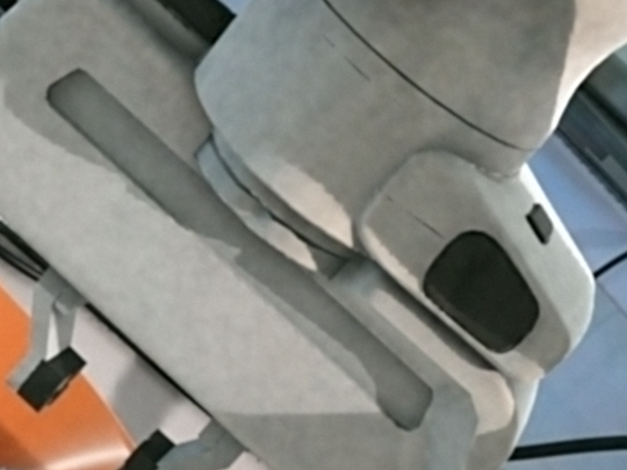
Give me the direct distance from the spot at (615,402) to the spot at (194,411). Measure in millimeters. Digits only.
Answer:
243
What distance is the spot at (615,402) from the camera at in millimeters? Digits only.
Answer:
856
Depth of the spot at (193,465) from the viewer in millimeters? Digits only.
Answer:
447
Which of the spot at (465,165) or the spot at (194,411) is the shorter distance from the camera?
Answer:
spot at (465,165)
